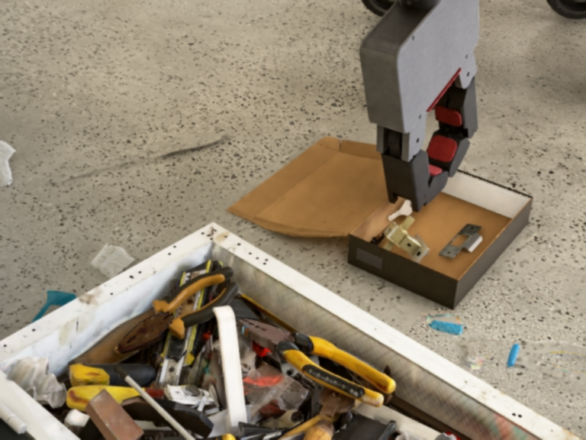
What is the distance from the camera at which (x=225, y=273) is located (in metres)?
0.93

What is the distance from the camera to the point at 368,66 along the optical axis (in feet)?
3.07

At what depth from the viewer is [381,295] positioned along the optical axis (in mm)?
1043

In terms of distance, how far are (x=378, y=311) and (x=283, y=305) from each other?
0.13 m

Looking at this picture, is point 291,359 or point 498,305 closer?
point 291,359

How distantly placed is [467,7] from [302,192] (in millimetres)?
324

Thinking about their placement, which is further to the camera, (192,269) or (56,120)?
(56,120)

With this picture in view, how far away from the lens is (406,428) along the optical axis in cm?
82.3

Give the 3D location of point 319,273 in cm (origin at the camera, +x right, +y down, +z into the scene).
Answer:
(3.1, 6.2, 107.2)

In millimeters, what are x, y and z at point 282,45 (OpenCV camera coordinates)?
(-17, -294, 1555)

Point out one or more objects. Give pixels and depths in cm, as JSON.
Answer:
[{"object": "door latch", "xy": [416, 247], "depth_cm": 106.2}, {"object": "clear plastic packaging", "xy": [282, 386], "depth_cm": 85.7}, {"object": "brown sanding block", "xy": [112, 413], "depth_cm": 77.8}]

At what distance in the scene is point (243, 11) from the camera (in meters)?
1.66

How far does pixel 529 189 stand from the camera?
1219 millimetres

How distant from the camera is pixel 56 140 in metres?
1.30

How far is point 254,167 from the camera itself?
125.1 centimetres

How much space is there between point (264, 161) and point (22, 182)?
322mm

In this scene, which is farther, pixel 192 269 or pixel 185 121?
pixel 185 121

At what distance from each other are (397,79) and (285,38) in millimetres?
684
